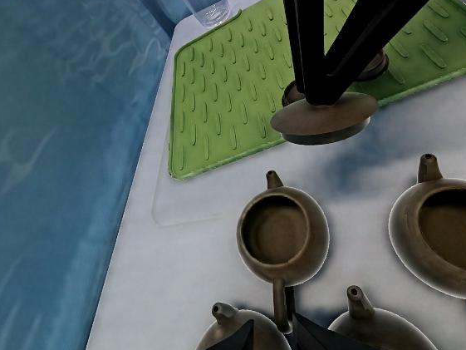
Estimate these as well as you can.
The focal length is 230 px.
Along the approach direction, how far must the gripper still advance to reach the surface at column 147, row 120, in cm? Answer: 26.5cm
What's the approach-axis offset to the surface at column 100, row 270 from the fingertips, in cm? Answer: 16.1cm
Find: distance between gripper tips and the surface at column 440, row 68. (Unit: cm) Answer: 27.6cm
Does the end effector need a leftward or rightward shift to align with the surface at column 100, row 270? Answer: left
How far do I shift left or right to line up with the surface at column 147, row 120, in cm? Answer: left 21.0cm
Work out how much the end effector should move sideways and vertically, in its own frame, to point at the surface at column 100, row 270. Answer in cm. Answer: left 20.2cm; down 3.4cm
